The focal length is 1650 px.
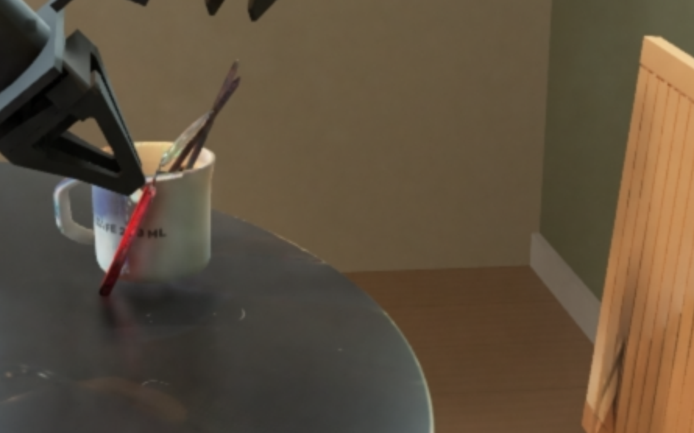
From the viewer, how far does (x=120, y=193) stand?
94.0 centimetres

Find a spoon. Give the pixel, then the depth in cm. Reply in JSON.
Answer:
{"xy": [187, 136], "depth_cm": 93.7}

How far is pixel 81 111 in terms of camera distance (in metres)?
0.891

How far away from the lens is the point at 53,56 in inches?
34.11

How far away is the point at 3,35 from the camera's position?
87.3cm

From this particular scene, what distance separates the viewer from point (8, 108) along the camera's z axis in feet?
2.836

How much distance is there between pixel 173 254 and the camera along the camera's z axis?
99.7 centimetres
